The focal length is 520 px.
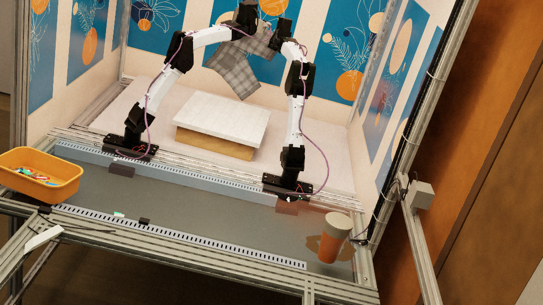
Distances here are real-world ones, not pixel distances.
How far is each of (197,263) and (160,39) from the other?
1.456 metres

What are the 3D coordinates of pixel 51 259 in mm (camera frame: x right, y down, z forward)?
(-1036, 506, 2461)

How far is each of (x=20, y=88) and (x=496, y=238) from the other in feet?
4.622

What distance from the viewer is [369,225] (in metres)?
1.772

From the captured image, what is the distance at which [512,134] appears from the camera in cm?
125.0

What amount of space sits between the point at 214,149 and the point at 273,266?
68.8 cm

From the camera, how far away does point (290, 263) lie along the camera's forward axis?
5.281 feet

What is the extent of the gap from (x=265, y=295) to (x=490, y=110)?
1.580m

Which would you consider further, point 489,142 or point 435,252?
point 435,252

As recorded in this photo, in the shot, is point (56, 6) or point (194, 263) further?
point (56, 6)

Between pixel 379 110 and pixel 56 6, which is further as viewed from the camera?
pixel 379 110

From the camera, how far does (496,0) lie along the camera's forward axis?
1557 mm

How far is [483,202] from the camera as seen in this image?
131.2 cm

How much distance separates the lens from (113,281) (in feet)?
7.974

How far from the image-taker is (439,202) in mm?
1596

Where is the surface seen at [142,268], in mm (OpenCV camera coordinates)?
(-630, 570, 2557)

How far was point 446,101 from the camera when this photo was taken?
5.764 feet
